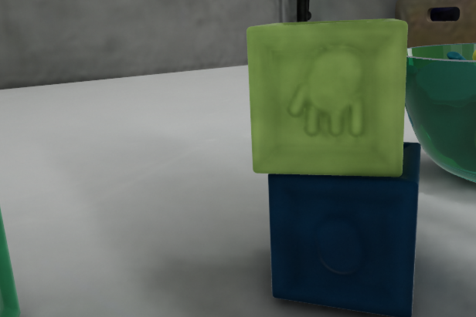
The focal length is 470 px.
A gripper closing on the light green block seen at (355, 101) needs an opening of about 2.1 inches.
